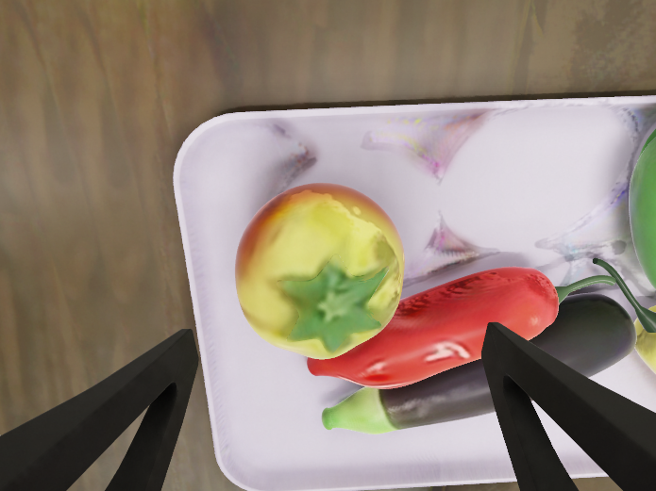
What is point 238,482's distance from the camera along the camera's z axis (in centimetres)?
23.2

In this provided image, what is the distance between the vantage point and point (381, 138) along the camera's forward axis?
0.167m

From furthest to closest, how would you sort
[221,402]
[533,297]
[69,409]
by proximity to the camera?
[221,402], [533,297], [69,409]

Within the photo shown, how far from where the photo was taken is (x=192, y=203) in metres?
0.177

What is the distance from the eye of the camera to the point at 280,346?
0.467ft

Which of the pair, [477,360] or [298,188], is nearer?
[298,188]

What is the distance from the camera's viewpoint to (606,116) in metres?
0.159

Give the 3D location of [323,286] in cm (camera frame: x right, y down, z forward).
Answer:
(-0.1, 1.4, 13.1)

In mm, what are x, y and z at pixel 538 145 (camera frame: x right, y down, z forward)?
(102, -49, 166)

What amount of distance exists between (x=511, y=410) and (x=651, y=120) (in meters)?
0.161

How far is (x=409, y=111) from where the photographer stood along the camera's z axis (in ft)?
0.501

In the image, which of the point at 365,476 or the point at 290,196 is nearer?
the point at 290,196

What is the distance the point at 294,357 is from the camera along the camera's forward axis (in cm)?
21.2

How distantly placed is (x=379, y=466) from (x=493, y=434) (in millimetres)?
72

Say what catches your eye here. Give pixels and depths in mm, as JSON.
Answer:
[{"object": "yellow red tomato", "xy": [330, 237], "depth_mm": 126}]

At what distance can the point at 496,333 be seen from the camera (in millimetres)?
103

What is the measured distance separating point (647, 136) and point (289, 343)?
19.2 centimetres

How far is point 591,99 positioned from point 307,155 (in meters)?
0.130
